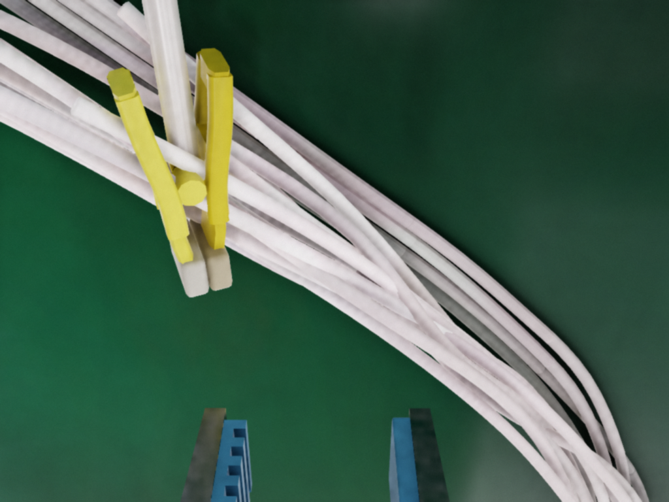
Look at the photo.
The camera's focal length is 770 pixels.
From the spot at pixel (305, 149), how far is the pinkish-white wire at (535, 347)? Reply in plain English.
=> Straight-line distance, the spot at pixel (305, 149) to the pinkish-white wire at (535, 347): 94 mm.
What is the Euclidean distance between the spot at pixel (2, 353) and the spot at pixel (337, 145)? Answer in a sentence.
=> A straight line from the spot at pixel (2, 353) to the spot at pixel (337, 145) would be 144 mm long.
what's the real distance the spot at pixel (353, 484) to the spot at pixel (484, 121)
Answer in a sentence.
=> Between the spot at pixel (353, 484) and the spot at pixel (484, 121), the distance is 163 mm.
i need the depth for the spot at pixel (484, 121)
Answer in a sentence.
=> From the look of it, the spot at pixel (484, 121) is 190 mm from the camera.
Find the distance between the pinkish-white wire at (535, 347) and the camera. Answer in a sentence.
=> The camera is separated from the pinkish-white wire at (535, 347) by 231 mm.
